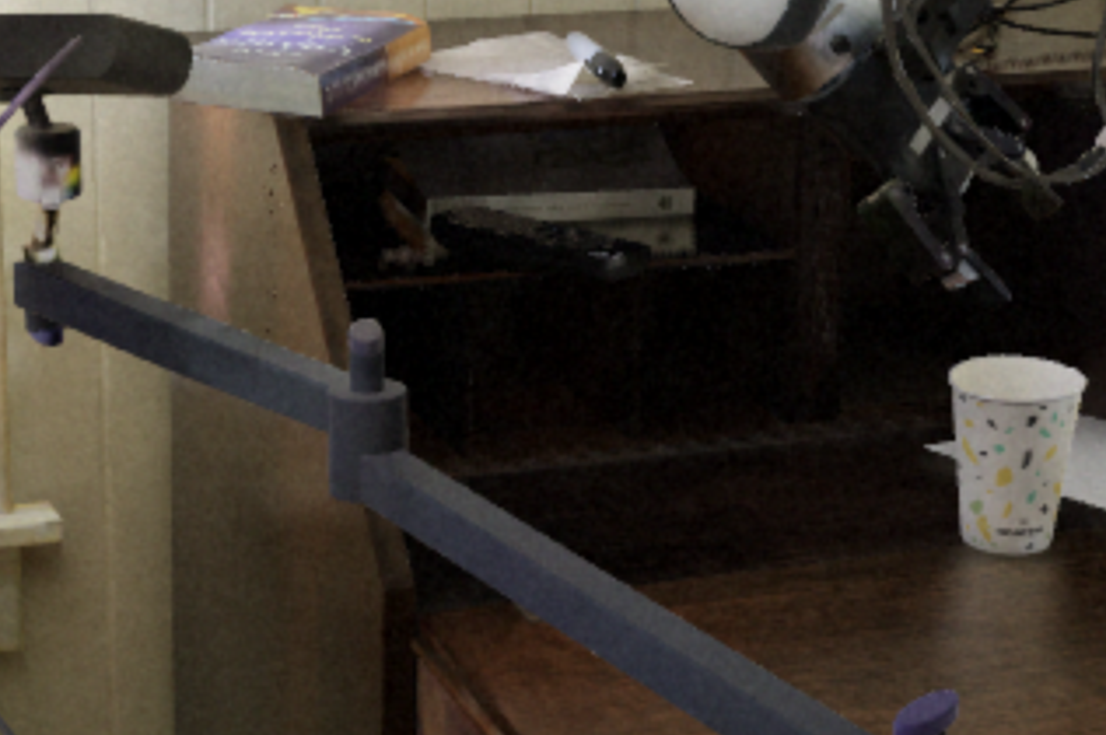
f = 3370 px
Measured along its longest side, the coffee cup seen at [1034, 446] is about 0.4 feet.
